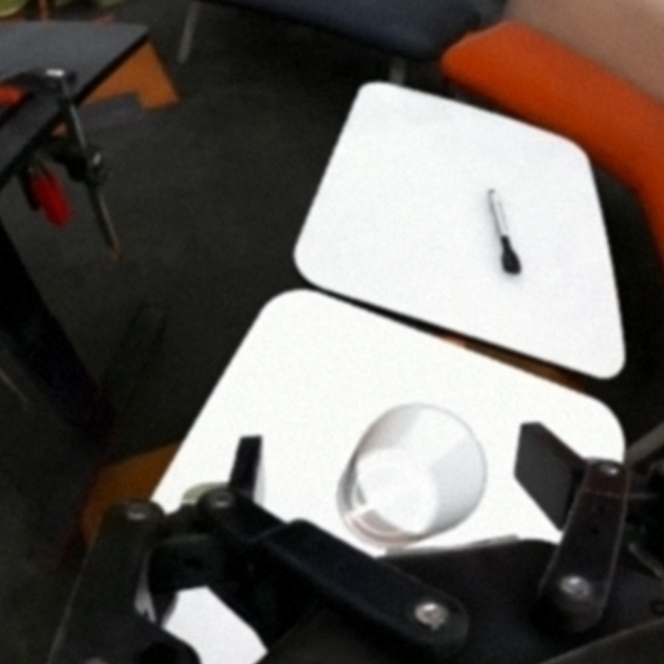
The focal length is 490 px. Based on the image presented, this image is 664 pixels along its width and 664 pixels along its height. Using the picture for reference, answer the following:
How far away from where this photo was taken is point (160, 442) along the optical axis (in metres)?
0.960

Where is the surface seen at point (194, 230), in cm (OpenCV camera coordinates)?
(-37.4, -27.5, 127.2)

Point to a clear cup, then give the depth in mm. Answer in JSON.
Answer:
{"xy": [435, 477], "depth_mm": 344}

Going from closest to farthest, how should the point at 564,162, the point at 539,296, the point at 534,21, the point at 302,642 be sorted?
1. the point at 302,642
2. the point at 539,296
3. the point at 564,162
4. the point at 534,21

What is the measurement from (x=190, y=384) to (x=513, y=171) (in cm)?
78.3

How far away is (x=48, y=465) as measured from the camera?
88.6cm

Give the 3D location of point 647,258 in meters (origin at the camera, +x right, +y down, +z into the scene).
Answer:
(1.151, -0.247, 1.507)

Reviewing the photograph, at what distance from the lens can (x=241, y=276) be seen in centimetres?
121.3

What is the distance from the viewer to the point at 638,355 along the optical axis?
126.6 cm

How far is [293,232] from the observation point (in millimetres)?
1314

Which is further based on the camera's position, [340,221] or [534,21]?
[534,21]

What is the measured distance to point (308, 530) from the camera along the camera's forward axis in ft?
0.290

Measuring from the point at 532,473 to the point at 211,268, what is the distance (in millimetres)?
1149

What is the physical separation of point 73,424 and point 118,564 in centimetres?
79.9

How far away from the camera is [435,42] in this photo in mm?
1246

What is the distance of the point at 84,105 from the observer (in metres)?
1.531

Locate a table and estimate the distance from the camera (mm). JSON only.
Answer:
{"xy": [391, 213], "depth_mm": 504}

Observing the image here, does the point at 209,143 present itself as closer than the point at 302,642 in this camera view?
No

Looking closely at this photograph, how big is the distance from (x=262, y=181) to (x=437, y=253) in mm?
1047
